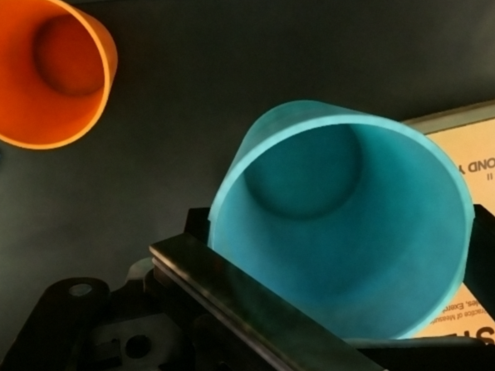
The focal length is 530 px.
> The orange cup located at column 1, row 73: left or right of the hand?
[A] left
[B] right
[A]
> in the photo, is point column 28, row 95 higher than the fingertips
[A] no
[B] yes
[B]
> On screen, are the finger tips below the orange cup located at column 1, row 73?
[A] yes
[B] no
[A]
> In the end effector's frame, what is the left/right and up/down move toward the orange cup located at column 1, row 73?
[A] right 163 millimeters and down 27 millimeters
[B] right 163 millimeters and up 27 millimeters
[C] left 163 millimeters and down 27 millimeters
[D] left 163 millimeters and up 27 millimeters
[D]
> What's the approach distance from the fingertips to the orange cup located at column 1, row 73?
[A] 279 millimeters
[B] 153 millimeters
[B]
